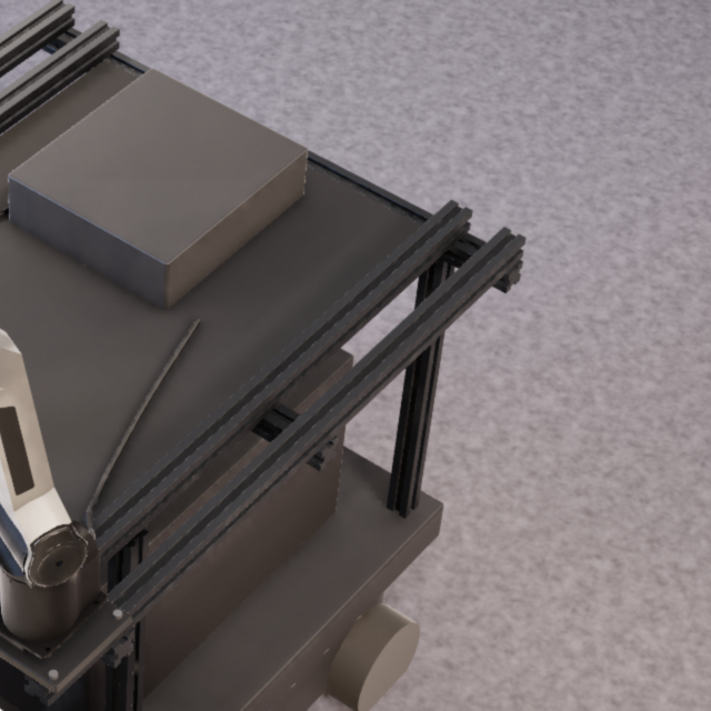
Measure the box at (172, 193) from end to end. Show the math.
Physical size ≈ 24.6 cm
Edge pixels: (65, 132), (251, 238)
Apparent size = √((251 - 65)² + (238 - 132)²) = 214 px
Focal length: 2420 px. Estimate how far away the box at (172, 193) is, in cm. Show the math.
Distance = focal length · physical size / apparent size = 2420 · 24.6 / 214 = 278.2 cm
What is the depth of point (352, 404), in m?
2.54
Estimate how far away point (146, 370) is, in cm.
259.2
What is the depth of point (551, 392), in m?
3.60
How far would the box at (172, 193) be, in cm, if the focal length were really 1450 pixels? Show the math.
Distance = focal length · physical size / apparent size = 1450 · 24.6 / 214 = 166.7 cm
